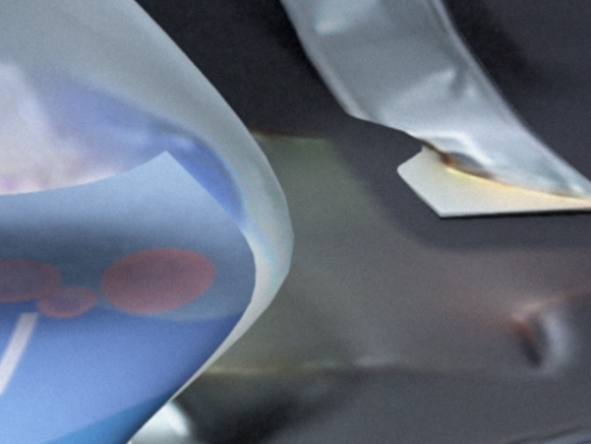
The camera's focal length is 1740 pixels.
depth of the surface at <569, 432> = 26.3 cm
the surface at <318, 392> distance from the surface at <569, 432> = 3.9 cm
viewer distance to the surface at <369, 364> = 27.2 cm
the surface at <360, 122> depth from viewpoint = 33.8 cm
the surface at <372, 226> distance from viewpoint = 30.6 cm
camera depth of the surface at <392, 341> = 27.8 cm
sensor-to-surface at <318, 392> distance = 26.4 cm
distance camera to the surface at <319, 434> = 25.6 cm
